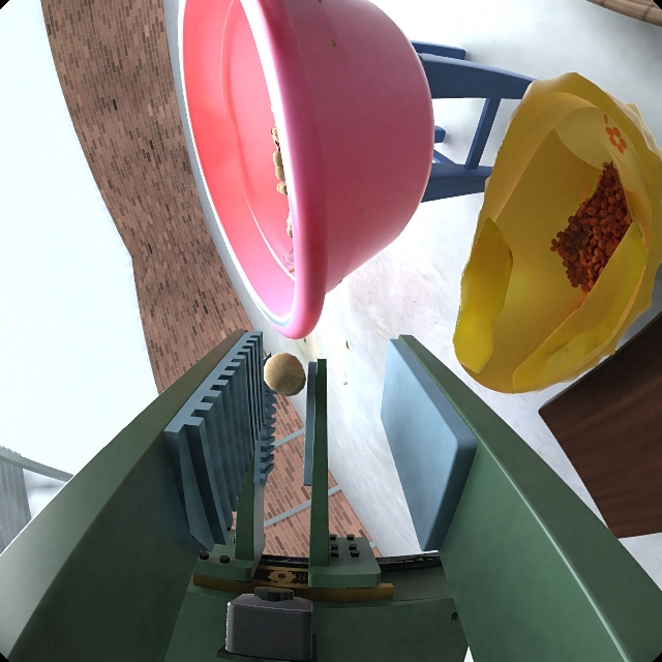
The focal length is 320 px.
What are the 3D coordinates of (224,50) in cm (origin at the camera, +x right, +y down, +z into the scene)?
(-13.3, -35.2, 27.3)

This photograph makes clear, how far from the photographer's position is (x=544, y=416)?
313 millimetres

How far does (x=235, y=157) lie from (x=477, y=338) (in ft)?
1.36

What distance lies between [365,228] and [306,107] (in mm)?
109

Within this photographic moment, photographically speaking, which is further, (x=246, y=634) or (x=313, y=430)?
(x=313, y=430)

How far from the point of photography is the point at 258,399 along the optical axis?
0.07 meters

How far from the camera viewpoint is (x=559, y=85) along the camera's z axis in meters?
0.11

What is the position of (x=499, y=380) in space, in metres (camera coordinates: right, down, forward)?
(0.188, 0.055, 0.319)

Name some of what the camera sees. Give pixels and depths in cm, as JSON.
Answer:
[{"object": "pink plastic basin", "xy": [339, 127], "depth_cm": 14.3}, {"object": "tan peanut pod", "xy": [278, 370], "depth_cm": 9.6}]

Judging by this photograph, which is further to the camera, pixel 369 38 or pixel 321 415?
pixel 369 38

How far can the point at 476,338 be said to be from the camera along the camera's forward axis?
1.014 feet

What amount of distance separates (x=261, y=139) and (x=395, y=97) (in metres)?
0.33

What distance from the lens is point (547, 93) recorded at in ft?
0.42

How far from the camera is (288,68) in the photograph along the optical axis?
3.84 inches

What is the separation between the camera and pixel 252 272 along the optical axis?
0.41 meters

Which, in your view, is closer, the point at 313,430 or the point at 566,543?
the point at 566,543

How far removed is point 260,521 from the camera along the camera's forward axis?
0.11 m

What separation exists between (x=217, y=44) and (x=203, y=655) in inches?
20.74
